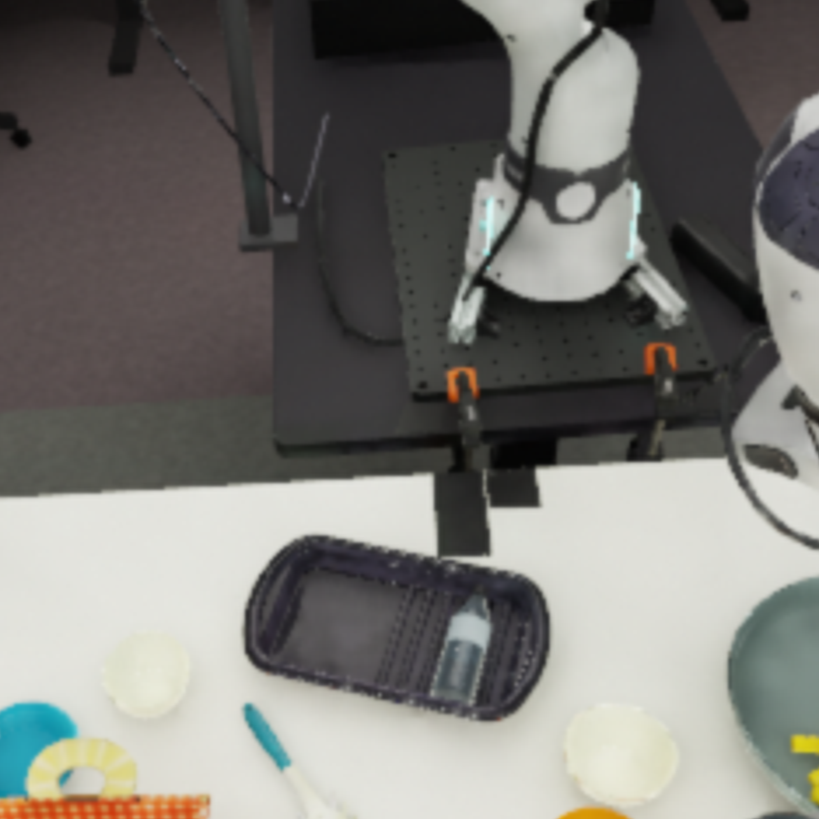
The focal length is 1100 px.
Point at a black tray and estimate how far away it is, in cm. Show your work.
Position in the image: (393, 600)
Opposite edges: (248, 597), (549, 657)
Size in the image = sqrt((549 - 248)^2 + (657 - 597)^2) = 307 px
Actual size ≈ 25.8 cm
Distance = focal length * actual size / size in the image = 1100 * 25.8 / 307 = 92.4 cm
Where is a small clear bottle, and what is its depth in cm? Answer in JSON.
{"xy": [460, 635], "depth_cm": 91.0}
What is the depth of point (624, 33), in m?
1.555
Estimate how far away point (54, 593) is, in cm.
102.7
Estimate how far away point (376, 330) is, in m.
1.205
